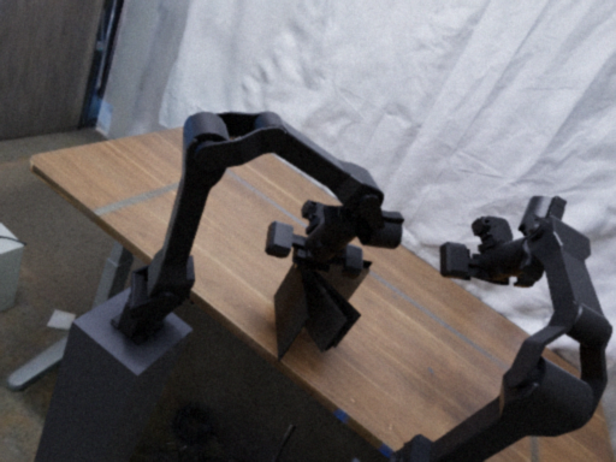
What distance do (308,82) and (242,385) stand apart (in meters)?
1.21

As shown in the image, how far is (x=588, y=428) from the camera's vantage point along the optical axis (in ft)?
3.74

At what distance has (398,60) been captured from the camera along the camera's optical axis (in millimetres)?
1280

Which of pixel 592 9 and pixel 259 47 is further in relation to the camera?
pixel 259 47

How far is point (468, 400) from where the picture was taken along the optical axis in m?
1.01

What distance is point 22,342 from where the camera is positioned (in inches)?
61.12

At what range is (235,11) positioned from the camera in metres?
1.40

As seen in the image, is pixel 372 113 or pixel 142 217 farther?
pixel 372 113

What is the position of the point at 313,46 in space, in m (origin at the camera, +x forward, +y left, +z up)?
(1.366, -0.017, 0.565)

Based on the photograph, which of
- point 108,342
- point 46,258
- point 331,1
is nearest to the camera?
point 108,342

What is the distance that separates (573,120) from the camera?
1.16m

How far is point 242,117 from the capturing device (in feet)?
1.97

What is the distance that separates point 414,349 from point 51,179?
0.90 meters

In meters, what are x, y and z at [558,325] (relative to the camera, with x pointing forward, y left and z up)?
(0.504, -0.283, -0.107)

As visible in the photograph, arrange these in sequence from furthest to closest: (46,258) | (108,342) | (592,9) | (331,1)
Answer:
1. (46,258)
2. (331,1)
3. (592,9)
4. (108,342)

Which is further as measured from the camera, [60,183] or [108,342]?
[60,183]

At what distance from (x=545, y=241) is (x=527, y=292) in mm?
826

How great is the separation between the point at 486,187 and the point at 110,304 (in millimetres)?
1038

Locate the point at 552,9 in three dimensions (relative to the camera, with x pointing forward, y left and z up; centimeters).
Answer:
(110.2, -60.5, 54.8)

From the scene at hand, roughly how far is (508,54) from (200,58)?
3.165ft

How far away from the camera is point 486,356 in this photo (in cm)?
118.1

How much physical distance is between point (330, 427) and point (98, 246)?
1.31 meters

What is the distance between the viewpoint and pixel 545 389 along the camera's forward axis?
0.47m
